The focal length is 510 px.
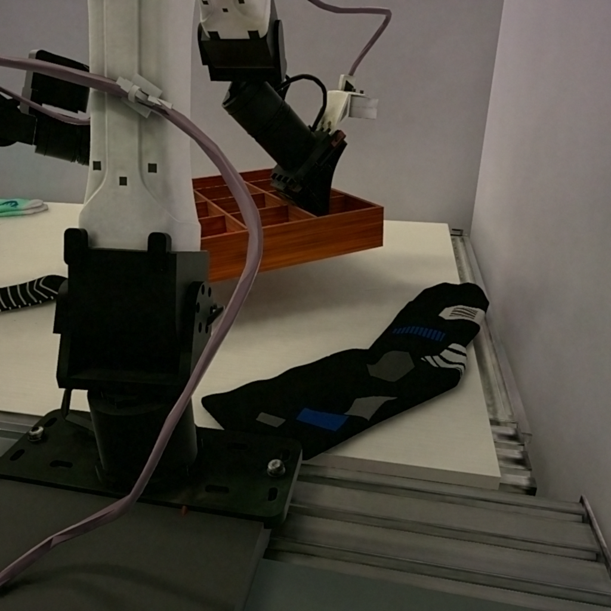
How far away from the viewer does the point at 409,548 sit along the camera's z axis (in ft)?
1.027

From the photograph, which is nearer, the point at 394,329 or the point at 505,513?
the point at 505,513

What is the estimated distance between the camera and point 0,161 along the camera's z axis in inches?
45.31

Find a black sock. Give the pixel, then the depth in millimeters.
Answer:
(434, 327), 558 millimeters

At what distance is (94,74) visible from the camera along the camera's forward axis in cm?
27.3

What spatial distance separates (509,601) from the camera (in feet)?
0.924

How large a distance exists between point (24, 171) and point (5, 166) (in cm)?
4.9

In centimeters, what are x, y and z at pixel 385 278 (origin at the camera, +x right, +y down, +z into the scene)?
(11.6, -3.9, 73.0)

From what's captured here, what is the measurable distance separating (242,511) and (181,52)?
274 millimetres

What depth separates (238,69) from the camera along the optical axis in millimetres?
559

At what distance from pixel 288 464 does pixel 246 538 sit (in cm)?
5.9

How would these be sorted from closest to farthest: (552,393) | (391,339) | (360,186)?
(552,393) → (391,339) → (360,186)

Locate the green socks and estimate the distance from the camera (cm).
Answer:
[15,204], 108.0 cm

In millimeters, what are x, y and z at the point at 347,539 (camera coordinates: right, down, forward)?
(27, 147, 319)

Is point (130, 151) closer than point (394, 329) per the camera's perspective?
Yes

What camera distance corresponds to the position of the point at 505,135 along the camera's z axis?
742mm

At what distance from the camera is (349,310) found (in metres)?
0.631

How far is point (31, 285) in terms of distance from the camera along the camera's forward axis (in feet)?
2.242

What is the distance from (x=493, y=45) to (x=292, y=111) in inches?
19.01
